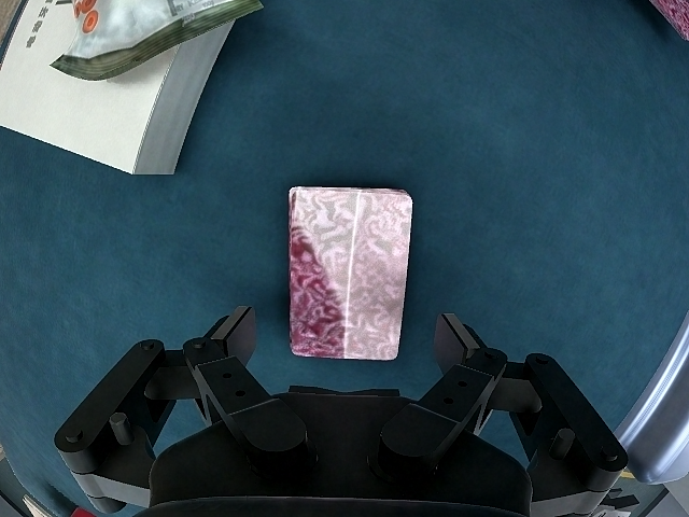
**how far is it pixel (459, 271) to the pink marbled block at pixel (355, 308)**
~5.9 cm

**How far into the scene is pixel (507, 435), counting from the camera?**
~19.4 cm

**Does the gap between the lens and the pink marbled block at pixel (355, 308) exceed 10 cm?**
yes

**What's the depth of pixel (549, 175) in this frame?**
~15.2 cm

